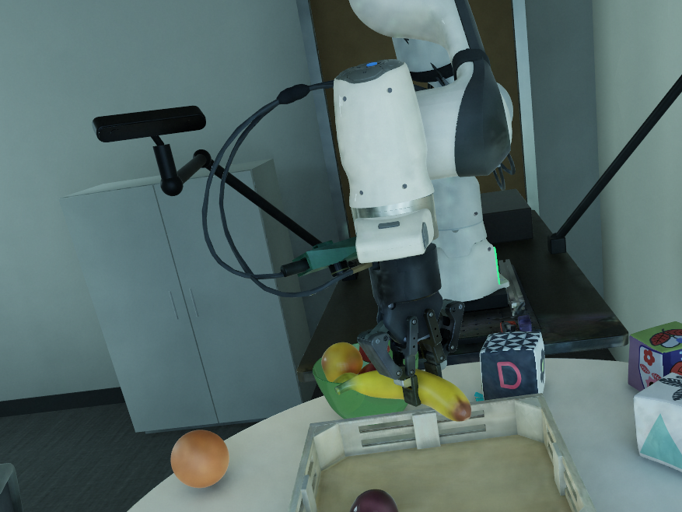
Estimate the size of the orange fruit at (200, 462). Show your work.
Physical span ≈ 7.2 cm
Edge pixels: (200, 429), (200, 487)
Span in the image = 487 − 429 = 58 px
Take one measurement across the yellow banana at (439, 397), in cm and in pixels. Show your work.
Physical span ≈ 3.4 cm
Edge pixels: (433, 409), (449, 381)
Span in the image = √((449 − 433)² + (409 − 381)²) = 32 px
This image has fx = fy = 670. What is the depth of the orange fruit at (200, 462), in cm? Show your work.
Depth = focal length × physical span ÷ span in the image = 670 × 7.2 ÷ 58 = 83.2 cm
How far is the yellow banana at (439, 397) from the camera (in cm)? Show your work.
Depth = focal length × physical span ÷ span in the image = 670 × 3.4 ÷ 32 = 71.2 cm
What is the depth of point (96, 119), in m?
1.054
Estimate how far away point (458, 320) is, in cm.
76.5
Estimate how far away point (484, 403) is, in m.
0.847
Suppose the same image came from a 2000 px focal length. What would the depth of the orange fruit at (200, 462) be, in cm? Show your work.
Depth = focal length × physical span ÷ span in the image = 2000 × 7.2 ÷ 58 = 248.3 cm
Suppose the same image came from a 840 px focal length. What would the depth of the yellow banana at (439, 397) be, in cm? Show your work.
Depth = focal length × physical span ÷ span in the image = 840 × 3.4 ÷ 32 = 89.2 cm
